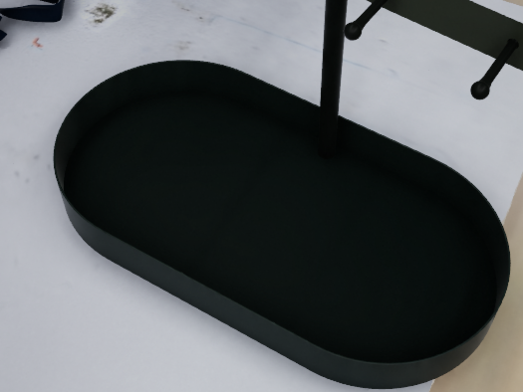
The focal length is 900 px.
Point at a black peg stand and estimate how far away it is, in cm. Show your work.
Location: (244, 169)
Endpoints: (132, 67), (506, 238)
Size in pixels = √((506 - 132)² + (238 - 67)²) = 411 px
Actual size ≈ 27.3 cm
Distance from the camera = focal length × actual size / size in pixels = 900 × 27.3 / 411 = 59.8 cm
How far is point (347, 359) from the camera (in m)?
0.482
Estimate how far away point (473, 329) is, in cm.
52.9
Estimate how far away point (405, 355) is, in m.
0.516
